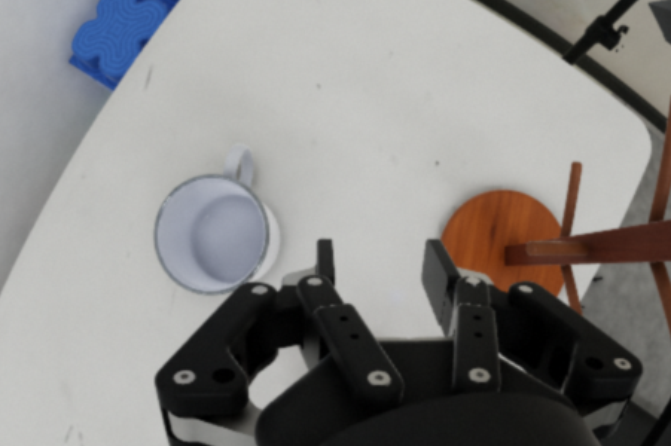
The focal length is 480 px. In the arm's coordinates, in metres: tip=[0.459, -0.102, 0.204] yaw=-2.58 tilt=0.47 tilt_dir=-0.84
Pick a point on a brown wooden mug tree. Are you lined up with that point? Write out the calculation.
Brown wooden mug tree: at (481, 229)
Where the gripper would land: (361, 260)
Error right in the picture ≈ 0.124 m
Error up in the picture ≈ 0.033 m
Picture right, in the arm's axes = (cos(yaw), sin(yaw)) = (cos(-2.58), sin(-2.58)) = (-0.846, -0.533)
Picture up, in the arm's axes = (-sin(yaw), cos(yaw)) = (0.533, -0.846)
Move = error right * picture right + error up * picture up = 0.124 * (-0.846, -0.533) + 0.033 * (0.533, -0.846) = (-0.087, -0.094) m
Goal = tip + move = (0.459, -0.102) + (-0.087, -0.094) = (0.372, -0.196) m
Length of the move = sqrt((-0.087)^2 + (-0.094)^2) = 0.128 m
Lined up (within 0.02 m)? 0.128 >= 0.02, so no
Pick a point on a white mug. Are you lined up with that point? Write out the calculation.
White mug: at (209, 228)
Where the gripper would land: (361, 260)
Error right in the picture ≈ -0.165 m
Error up in the picture ≈ 0.032 m
Picture right, in the arm's axes = (cos(yaw), sin(yaw)) = (cos(-2.58), sin(-2.58)) = (-0.846, -0.533)
Picture up, in the arm's axes = (-sin(yaw), cos(yaw)) = (0.533, -0.846)
Move = error right * picture right + error up * picture up = -0.165 * (-0.846, -0.533) + 0.032 * (0.533, -0.846) = (0.157, 0.061) m
Goal = tip + move = (0.459, -0.102) + (0.157, 0.061) = (0.616, -0.041) m
Length of the move = sqrt(0.157^2 + 0.061^2) = 0.168 m
Lined up (within 0.02 m)? 0.168 >= 0.02, so no
